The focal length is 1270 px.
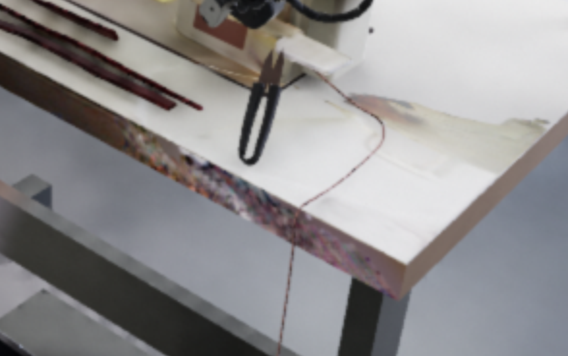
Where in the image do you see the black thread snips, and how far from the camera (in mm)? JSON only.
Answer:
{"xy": [259, 88], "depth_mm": 1069}

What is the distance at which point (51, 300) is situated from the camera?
185.4 centimetres

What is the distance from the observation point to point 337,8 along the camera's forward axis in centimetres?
112.8

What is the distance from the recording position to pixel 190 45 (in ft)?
3.944

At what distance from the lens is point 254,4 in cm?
98.1

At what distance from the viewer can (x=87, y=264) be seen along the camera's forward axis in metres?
1.662

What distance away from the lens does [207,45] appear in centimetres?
120.0

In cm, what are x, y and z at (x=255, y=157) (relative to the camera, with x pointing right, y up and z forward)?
(-2.3, 1.7, 104.8)

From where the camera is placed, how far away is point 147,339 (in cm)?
165.5

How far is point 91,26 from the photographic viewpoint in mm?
1195
